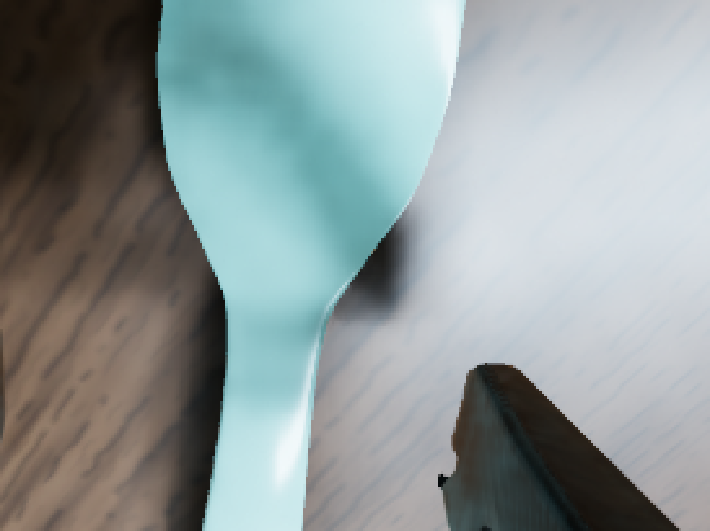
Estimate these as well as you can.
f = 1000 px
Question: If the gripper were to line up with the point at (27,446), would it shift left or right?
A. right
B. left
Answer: B

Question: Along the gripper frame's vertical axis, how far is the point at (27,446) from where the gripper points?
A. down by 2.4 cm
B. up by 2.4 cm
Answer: A

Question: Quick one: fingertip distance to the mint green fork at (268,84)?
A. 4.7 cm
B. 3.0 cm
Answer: B

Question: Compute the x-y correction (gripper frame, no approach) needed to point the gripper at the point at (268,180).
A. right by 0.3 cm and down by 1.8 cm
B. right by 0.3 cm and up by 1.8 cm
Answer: B

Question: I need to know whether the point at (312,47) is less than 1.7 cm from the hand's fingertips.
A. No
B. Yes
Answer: A

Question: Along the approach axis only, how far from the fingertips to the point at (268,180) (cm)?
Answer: 1.0 cm

